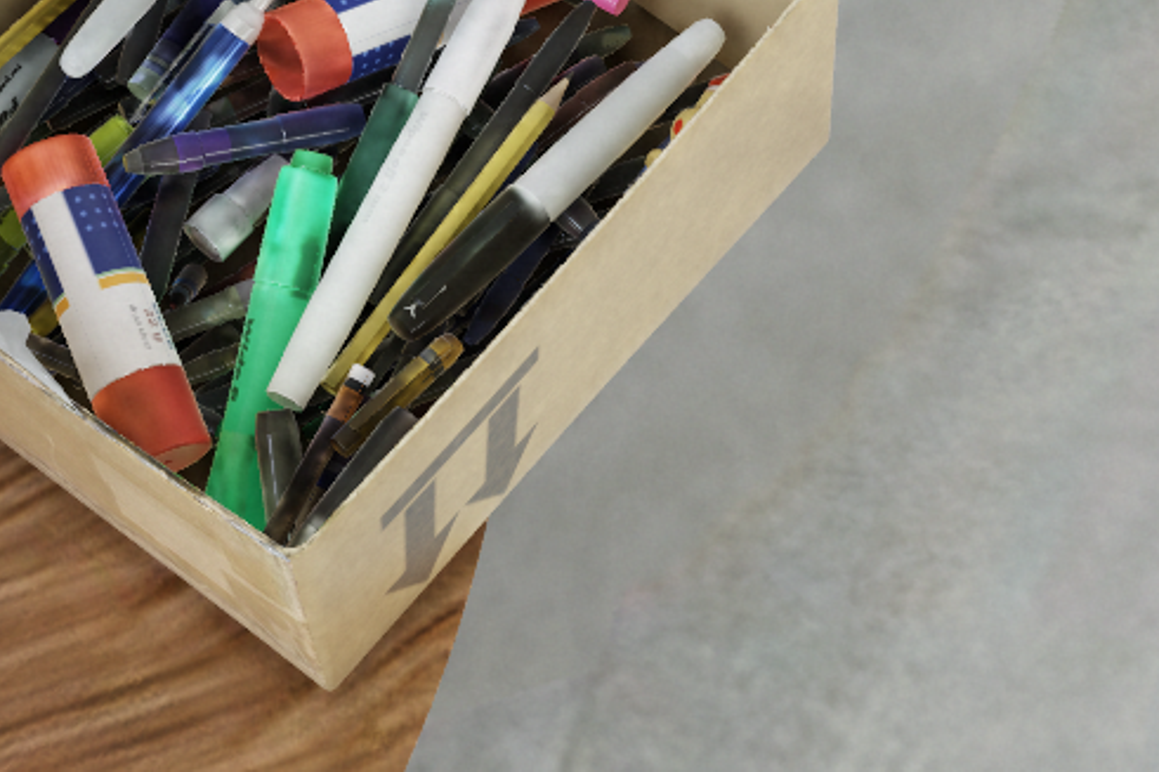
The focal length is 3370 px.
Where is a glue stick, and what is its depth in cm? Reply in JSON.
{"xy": [86, 260], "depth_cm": 93.2}
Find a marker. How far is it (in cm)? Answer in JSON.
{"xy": [567, 168], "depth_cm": 95.8}
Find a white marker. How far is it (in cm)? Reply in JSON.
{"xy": [395, 208], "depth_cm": 95.1}
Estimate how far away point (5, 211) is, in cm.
97.0
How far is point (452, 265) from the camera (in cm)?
93.7
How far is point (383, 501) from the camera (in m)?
0.875
